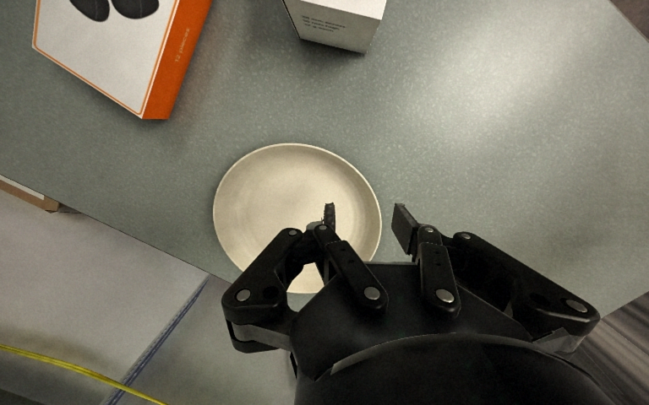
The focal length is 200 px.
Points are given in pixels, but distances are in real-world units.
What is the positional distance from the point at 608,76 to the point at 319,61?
34.4cm

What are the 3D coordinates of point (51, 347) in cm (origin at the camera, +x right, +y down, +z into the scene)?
(-55.1, 29.3, 40.9)

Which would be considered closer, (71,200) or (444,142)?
(444,142)

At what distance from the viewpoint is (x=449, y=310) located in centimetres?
6.8

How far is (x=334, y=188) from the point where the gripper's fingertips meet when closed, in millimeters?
135

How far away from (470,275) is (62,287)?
81.1 centimetres

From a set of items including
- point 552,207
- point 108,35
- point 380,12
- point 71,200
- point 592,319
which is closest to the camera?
point 592,319

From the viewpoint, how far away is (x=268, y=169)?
0.973ft

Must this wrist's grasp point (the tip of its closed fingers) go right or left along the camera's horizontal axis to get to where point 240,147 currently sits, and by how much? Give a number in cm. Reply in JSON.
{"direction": "left", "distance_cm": 15.5}

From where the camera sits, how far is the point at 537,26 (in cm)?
22.7

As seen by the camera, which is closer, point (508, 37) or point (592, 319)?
point (592, 319)

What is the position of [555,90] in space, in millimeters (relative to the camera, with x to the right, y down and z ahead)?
(284, -137, 248)

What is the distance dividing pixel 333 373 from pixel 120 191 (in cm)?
44.7

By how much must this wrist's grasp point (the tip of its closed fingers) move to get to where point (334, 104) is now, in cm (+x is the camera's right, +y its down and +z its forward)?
(-2.0, -14.0, 9.4)

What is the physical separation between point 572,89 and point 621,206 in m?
0.204

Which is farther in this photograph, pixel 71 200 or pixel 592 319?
pixel 71 200

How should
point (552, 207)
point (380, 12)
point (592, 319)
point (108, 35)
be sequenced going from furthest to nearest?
point (552, 207), point (108, 35), point (380, 12), point (592, 319)

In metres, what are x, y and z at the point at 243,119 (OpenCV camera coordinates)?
(-0.112, -0.115, 0.280)

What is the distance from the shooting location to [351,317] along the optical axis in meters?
0.071

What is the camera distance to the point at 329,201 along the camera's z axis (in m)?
0.311

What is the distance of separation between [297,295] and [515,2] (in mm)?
511

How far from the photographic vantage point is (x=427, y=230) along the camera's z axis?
0.122 metres

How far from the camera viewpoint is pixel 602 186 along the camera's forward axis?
0.289 metres

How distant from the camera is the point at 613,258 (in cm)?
33.1

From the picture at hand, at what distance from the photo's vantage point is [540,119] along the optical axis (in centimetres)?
26.1

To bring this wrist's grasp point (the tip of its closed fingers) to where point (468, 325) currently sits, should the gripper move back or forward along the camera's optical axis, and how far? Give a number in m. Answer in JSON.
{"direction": "back", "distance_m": 0.103}

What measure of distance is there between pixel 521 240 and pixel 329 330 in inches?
16.17
